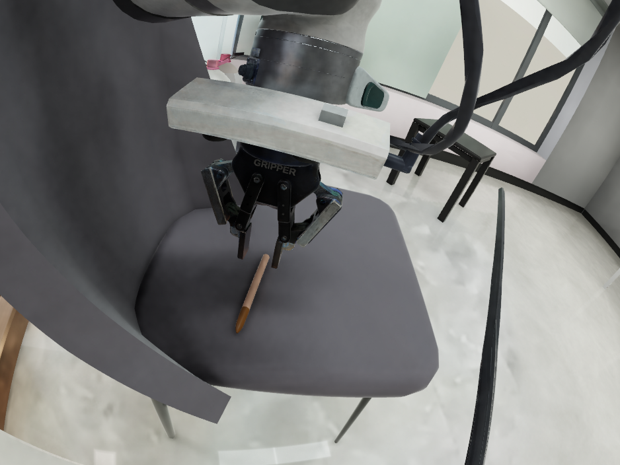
Which is closer to where the photo was taken from, the black furniture at 476,151 or the pen at 252,288?
pen

How much distance separates the camera from the surface at 573,375 (inches)? Leave out the unit.
35.6

Which object lies further away from the lens, the surface at 67,308 or the surface at 119,14?
surface at 119,14

What distance is the surface at 378,378 from the camera at (inches)? Leave out the unit.
12.0

The surface at 309,218 or the surface at 576,407: which one is farther away from the camera?
surface at 576,407

What distance is the surface at 349,1 from the camera at (inches)? Leave out the unit.
5.5

how far away is the black furniture at 476,151 from the pen at 252,288
[inches] Leave out the unit.
60.2

